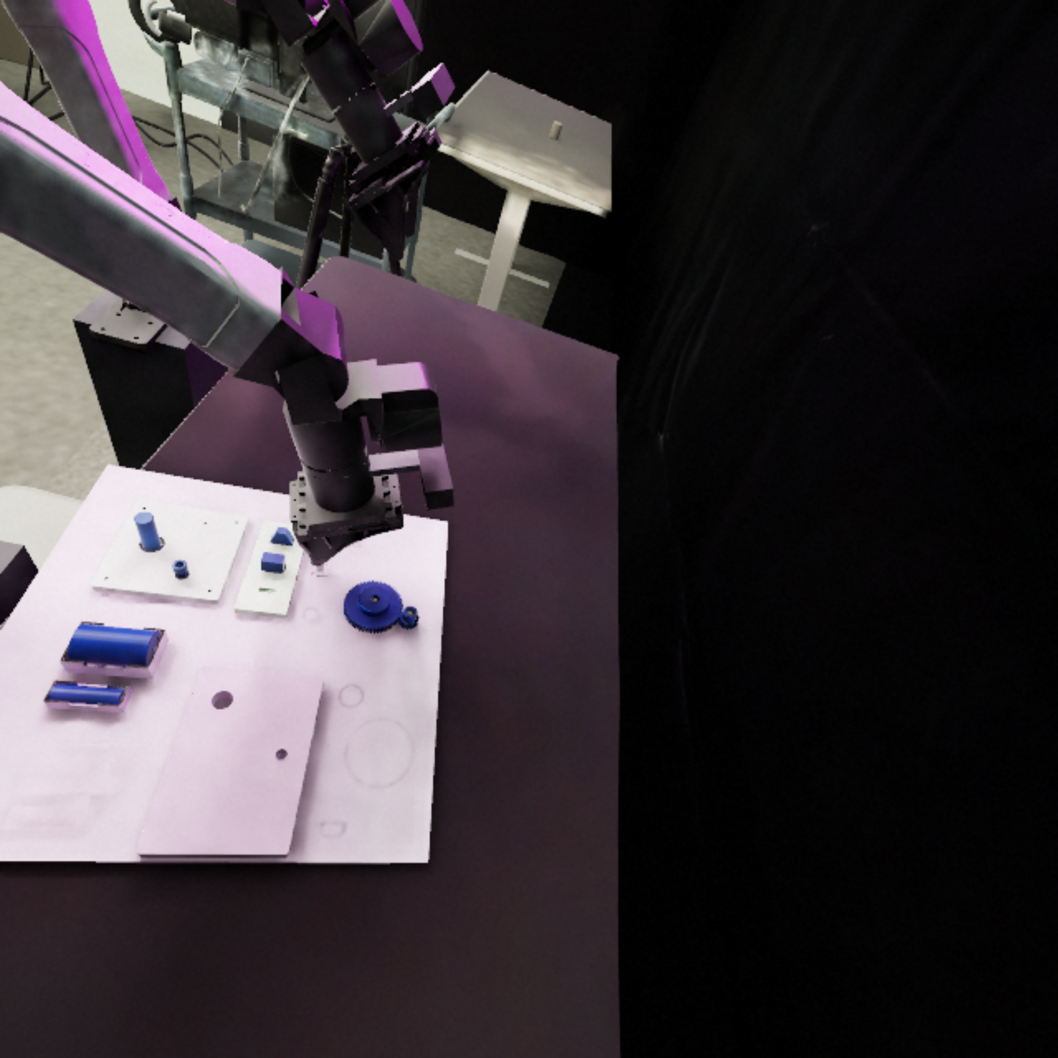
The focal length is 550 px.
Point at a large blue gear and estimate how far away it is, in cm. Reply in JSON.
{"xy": [377, 614], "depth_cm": 58.4}
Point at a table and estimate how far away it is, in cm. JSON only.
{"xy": [576, 177], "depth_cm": 183.7}
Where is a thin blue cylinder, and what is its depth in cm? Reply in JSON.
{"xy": [58, 693], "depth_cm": 45.1}
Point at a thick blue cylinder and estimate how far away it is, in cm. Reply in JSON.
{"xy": [116, 653], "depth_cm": 47.1}
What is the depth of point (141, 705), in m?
0.477
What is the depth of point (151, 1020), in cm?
36.8
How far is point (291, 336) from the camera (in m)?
0.359
